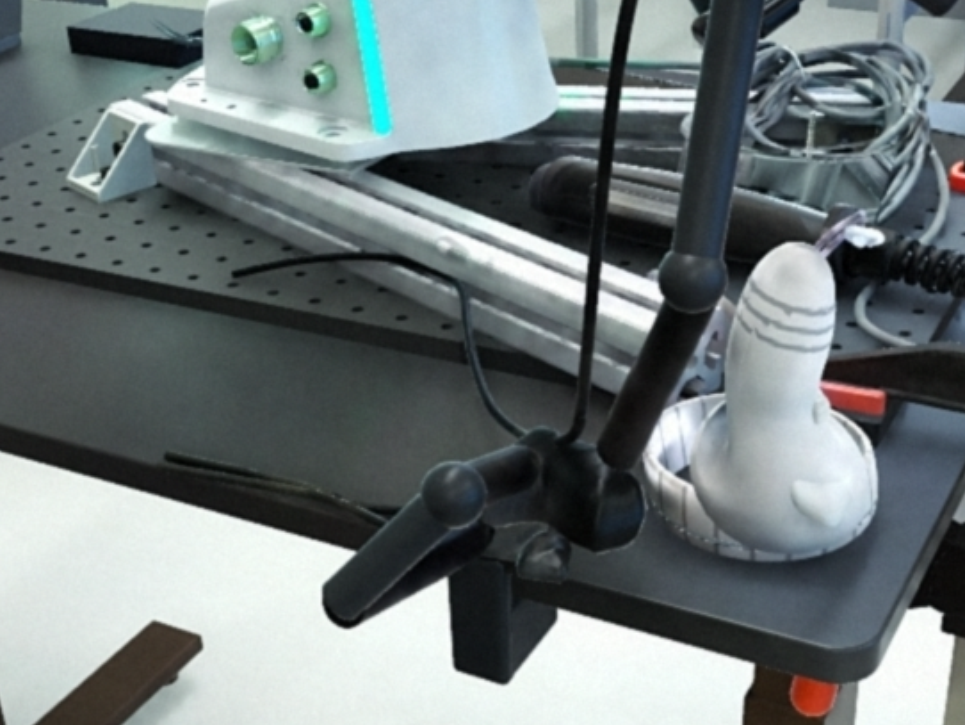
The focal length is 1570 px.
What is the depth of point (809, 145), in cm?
88.0
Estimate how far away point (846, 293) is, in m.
0.778
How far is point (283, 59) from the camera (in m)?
0.844
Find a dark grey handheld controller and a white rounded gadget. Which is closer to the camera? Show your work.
Dark grey handheld controller: pixel (816, 203), depth ≈ 81.5 cm
White rounded gadget: pixel (814, 483), depth ≈ 57.5 cm
Depths: 57.5 < 81.5
Closer: white rounded gadget
